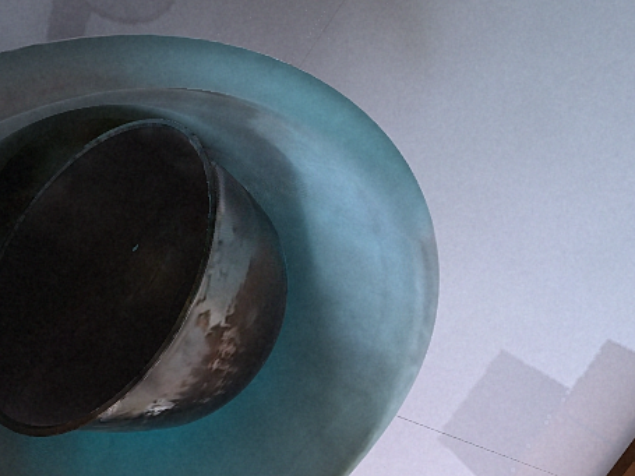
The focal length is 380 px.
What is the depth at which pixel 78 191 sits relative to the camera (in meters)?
0.376

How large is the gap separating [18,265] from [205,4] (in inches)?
12.90

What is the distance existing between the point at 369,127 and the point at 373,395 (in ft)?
0.722

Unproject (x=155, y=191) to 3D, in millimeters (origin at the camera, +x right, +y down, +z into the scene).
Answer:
(-180, -48, 418)

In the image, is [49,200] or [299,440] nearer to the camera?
[299,440]

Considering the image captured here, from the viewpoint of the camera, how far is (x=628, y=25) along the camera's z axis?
874 millimetres

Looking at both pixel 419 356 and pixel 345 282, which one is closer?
pixel 419 356

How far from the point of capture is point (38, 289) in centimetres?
36.5

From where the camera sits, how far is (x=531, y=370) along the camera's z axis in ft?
4.123

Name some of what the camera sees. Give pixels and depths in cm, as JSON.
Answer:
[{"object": "blackened pot", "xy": [115, 355], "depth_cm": 40.7}]

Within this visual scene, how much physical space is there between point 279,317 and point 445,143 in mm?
500

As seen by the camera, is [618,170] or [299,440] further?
[618,170]

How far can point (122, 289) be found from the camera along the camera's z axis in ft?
1.451

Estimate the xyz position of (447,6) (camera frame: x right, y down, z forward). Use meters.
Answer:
(0.185, -0.330, 0.600)

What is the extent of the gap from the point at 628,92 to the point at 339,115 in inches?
42.98

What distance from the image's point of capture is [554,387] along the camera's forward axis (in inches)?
56.67

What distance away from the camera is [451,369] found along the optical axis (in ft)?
3.183

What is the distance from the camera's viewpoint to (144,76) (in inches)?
5.62
